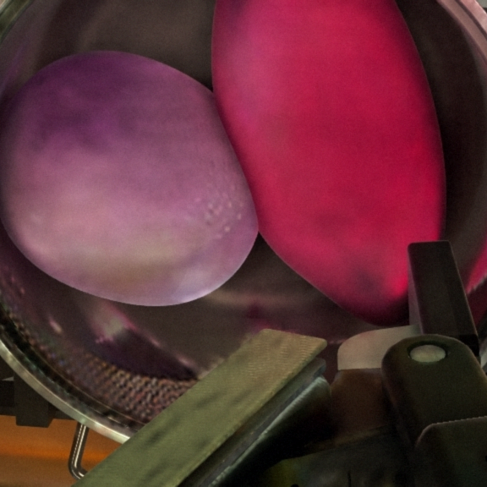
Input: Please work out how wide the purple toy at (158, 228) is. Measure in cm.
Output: 5.4
